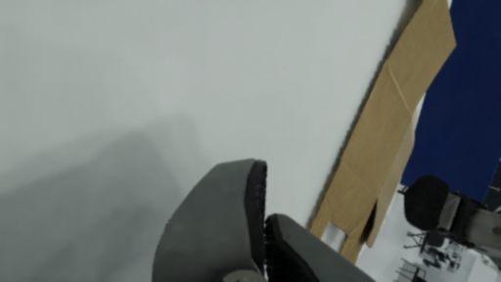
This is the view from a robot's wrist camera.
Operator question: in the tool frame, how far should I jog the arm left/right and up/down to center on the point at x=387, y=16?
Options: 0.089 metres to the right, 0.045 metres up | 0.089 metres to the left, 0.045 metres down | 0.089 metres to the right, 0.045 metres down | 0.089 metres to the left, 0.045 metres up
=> 0.089 metres to the right, 0.045 metres up
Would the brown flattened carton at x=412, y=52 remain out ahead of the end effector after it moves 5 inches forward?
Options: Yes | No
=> Yes
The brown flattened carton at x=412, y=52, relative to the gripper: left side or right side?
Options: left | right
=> right
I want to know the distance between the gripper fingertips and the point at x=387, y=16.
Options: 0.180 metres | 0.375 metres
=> 0.180 metres
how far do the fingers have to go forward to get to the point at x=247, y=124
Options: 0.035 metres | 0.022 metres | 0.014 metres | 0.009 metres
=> 0.035 metres
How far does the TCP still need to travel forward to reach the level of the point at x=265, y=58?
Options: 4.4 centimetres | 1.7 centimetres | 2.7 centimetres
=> 4.4 centimetres
